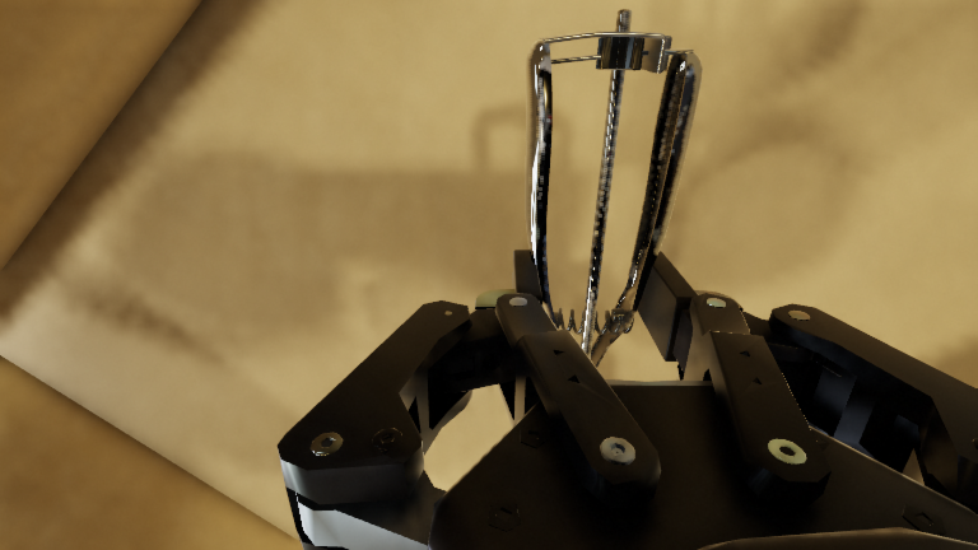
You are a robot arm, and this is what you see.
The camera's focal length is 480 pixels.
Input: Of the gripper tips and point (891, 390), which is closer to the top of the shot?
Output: the gripper tips
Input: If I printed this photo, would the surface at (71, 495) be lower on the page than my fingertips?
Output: yes
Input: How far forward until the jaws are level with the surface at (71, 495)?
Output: 5.6 centimetres
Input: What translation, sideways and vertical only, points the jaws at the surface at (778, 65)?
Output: 9.6 centimetres right / 6.7 centimetres up
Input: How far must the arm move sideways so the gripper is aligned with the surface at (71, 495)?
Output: 30.1 centimetres left
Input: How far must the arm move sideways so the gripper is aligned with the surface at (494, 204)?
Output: 3.2 centimetres left
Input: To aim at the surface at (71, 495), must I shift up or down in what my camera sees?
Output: down
